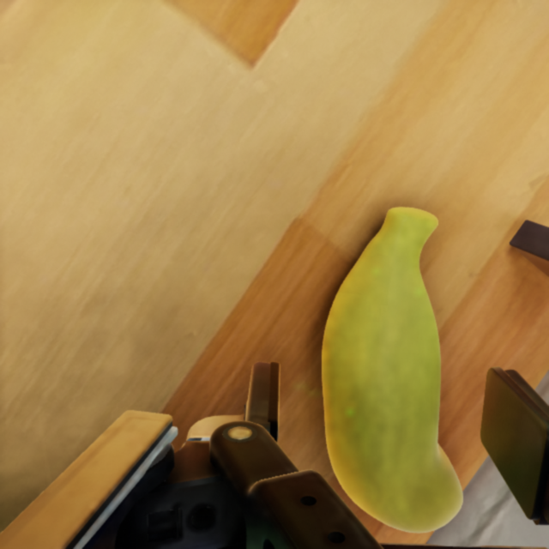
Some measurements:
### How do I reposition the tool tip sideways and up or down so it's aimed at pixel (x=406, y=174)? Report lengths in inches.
0.3 inches right and 2.3 inches up, roughly.

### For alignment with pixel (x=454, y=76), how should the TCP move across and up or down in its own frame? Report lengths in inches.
It's 0.8 inches right and 3.3 inches up.

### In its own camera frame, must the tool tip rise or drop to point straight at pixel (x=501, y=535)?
Down in the wrist-cam view.

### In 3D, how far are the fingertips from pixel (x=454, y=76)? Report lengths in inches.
3.4 inches from the fingertips.

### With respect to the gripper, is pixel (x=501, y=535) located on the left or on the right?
Right, that's it.

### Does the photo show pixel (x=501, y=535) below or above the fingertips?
Pixel (x=501, y=535) appears below the fingertips in the photo.

